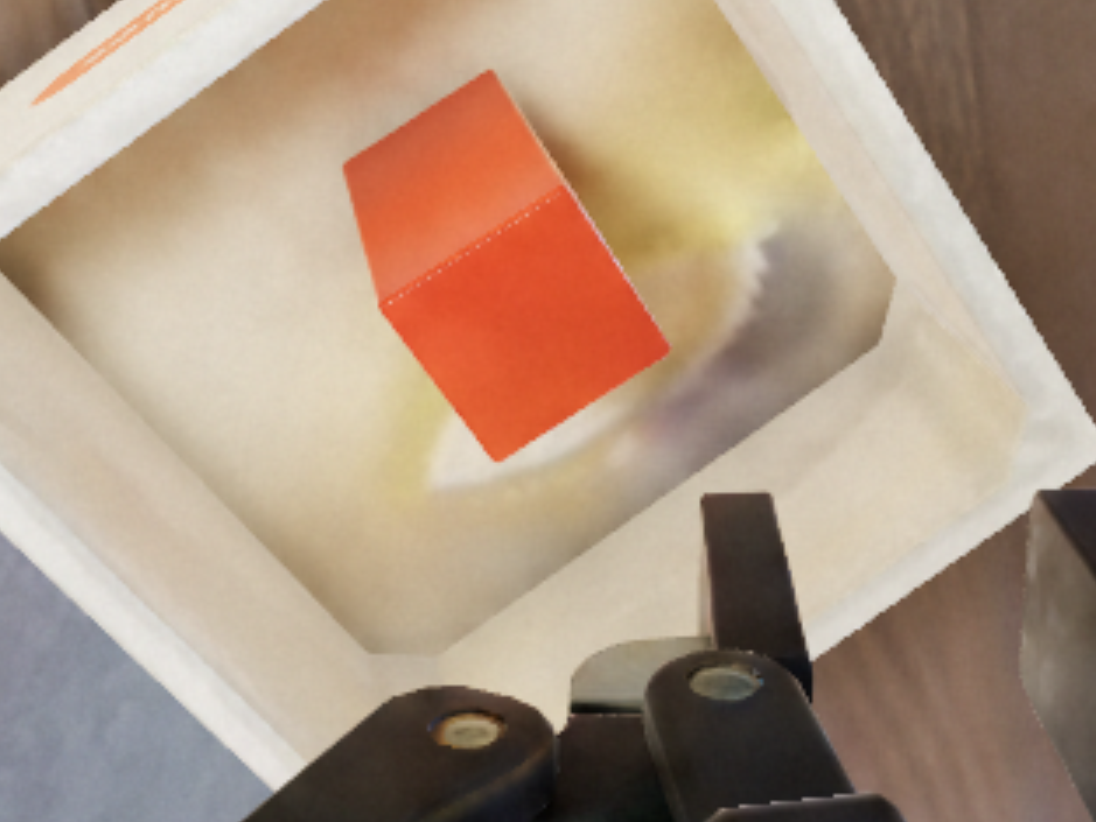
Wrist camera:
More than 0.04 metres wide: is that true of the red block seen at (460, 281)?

No.

